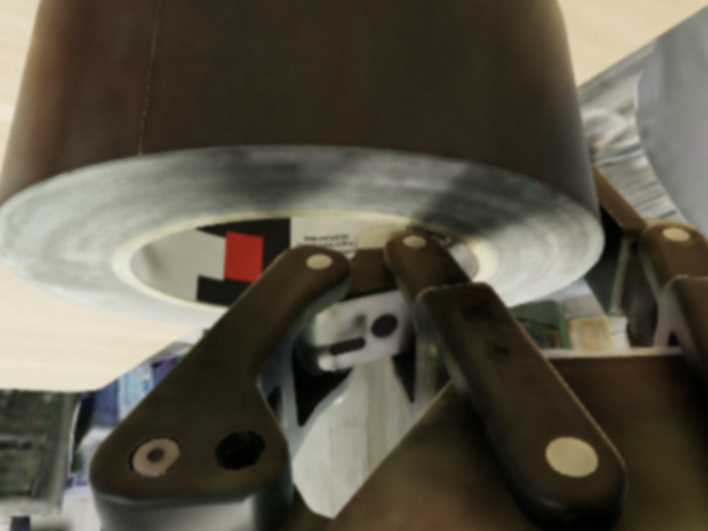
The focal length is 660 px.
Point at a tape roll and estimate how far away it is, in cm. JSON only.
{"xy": [343, 104], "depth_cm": 9.3}
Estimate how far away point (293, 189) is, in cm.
10.1
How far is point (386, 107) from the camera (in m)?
0.094
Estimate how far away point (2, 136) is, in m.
0.282
